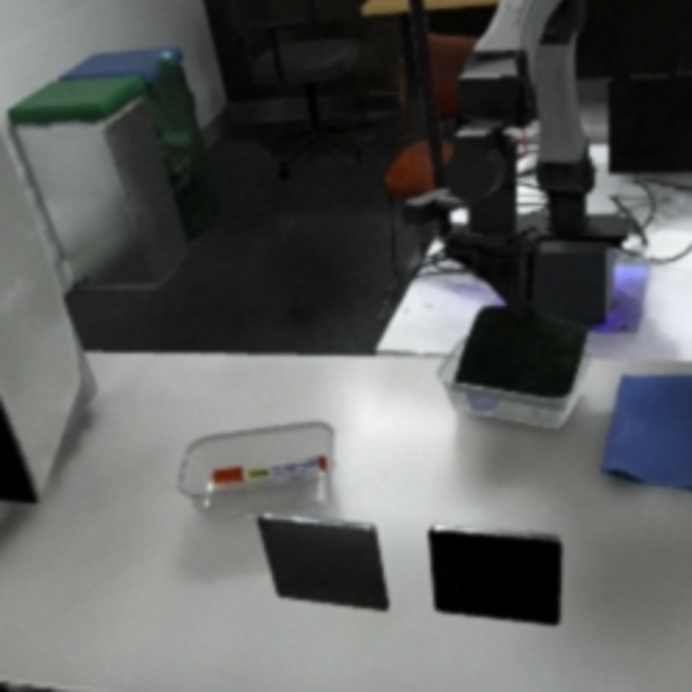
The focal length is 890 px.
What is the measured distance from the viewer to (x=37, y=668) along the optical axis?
0.859 meters

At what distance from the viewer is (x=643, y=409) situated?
1.031 m

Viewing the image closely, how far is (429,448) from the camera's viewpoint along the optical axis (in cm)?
104.6

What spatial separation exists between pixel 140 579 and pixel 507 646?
0.396 m

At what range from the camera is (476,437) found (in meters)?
1.050

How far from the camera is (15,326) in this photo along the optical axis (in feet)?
2.118

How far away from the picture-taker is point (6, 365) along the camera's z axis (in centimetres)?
63.3

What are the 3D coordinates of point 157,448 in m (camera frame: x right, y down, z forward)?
(-0.237, 0.133, 1.136)

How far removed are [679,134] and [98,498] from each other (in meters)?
1.427

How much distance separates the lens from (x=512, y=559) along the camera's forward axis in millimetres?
576

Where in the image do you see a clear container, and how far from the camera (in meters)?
(223, 454), 1.055 meters

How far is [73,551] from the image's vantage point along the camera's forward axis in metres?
0.996

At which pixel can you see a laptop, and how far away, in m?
[676, 115], 1.863 m

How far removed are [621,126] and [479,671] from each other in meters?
1.439

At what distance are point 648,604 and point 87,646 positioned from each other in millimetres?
545

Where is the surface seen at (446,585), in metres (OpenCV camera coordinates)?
(0.071, 0.168, 0.608)
